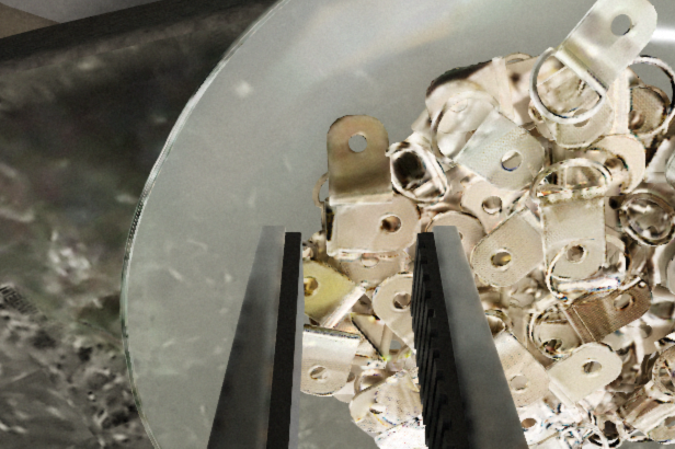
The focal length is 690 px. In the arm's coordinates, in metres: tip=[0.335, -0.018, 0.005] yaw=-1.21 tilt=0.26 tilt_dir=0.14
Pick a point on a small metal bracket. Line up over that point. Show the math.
Small metal bracket: at (564, 373)
Going straight down, the gripper lands at: (348, 215)
Offset right in the image ≈ 0.054 m
Offset up in the image ≈ -0.043 m
Image right, in the arm's axes = (cos(yaw), sin(yaw)) = (cos(-1.21), sin(-1.21)) = (0.353, -0.936)
Image up, in the arm's axes = (-sin(yaw), cos(yaw)) = (0.936, 0.353)
Move = offset right × image right + offset up × image up = 0.054 × (0.353, -0.936) + (-0.043) × (0.936, 0.353) = (-0.021, -0.066) m
Target = tip + move = (0.335, -0.018) + (-0.021, -0.066) = (0.314, -0.084) m
Length of the move = √((-0.021)² + (-0.066)²) = 0.069 m
Lined up before moving (within 0.02 m)? 0.069 ≥ 0.02, so no
